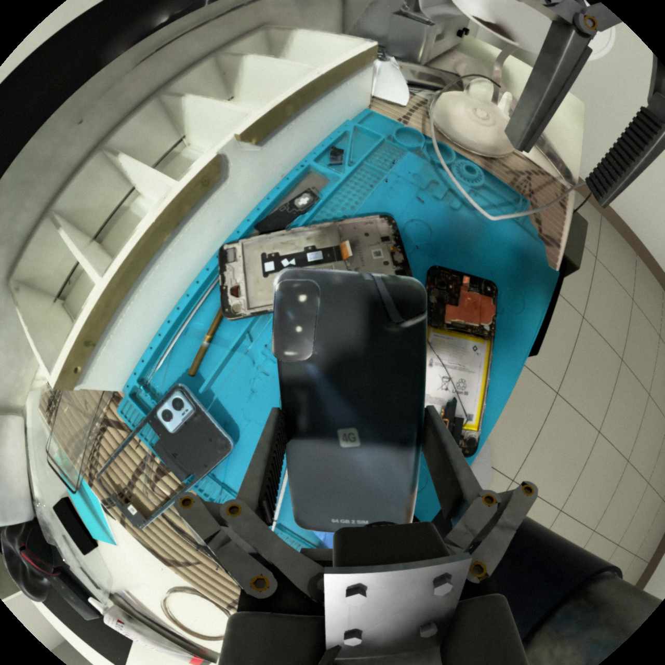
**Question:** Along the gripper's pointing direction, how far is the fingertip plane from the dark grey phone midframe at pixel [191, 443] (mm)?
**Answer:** 20 mm or so.

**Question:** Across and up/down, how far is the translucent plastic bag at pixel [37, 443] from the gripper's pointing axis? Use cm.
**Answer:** Shift 39.3 cm left and 10.9 cm down.

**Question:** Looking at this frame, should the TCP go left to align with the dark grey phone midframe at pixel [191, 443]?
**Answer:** yes

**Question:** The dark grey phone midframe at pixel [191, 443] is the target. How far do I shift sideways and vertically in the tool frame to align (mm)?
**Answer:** Move 129 mm left and 57 mm down.

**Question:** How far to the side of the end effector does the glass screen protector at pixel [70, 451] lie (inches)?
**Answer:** Probably 12.2 in left.

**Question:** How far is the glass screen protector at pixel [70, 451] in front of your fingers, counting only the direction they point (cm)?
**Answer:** Looks like 0.9 cm.

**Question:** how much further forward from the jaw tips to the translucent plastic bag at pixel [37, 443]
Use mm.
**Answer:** Roughly 8 mm.

